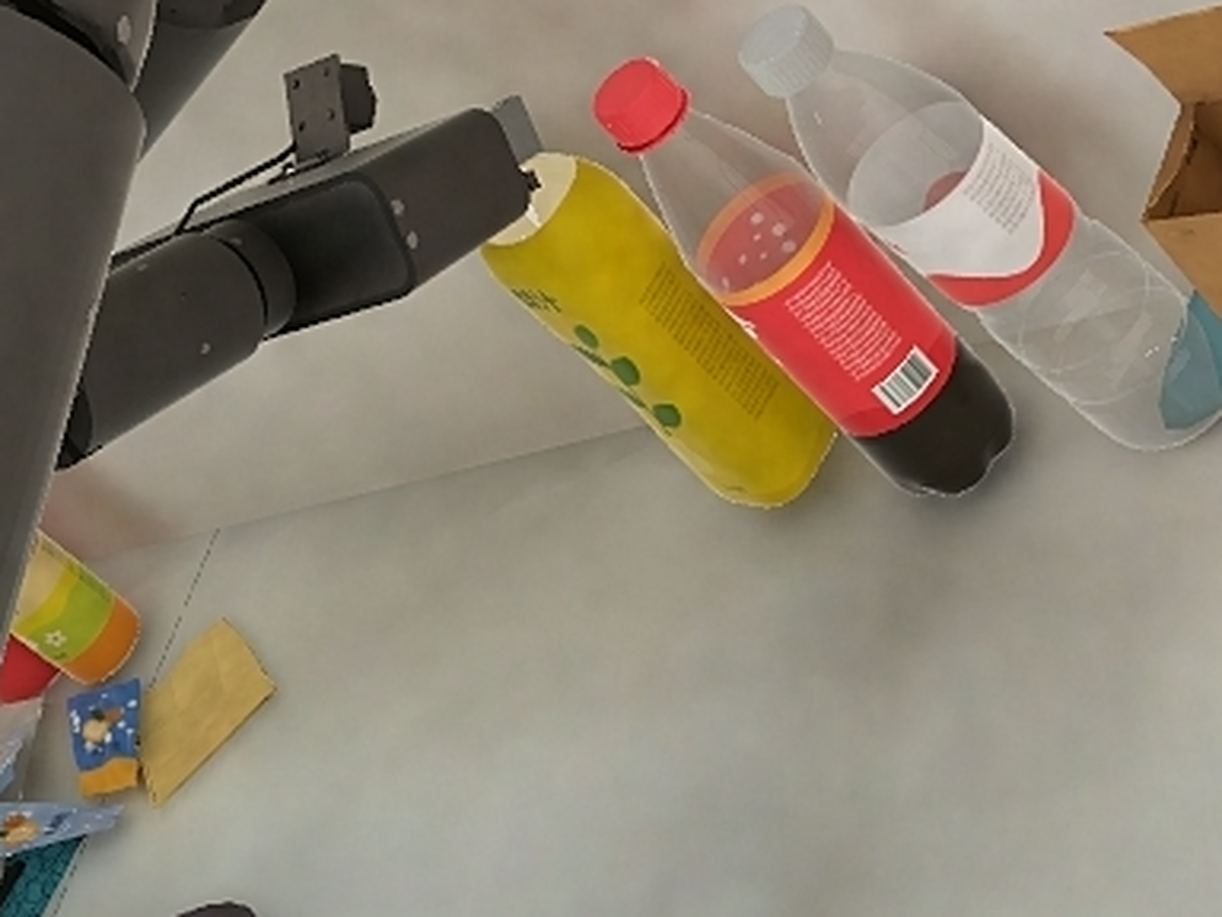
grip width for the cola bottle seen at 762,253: 5.7 cm.
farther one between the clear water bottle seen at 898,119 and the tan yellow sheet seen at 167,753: The tan yellow sheet.
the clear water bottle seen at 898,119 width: 5.6 cm.
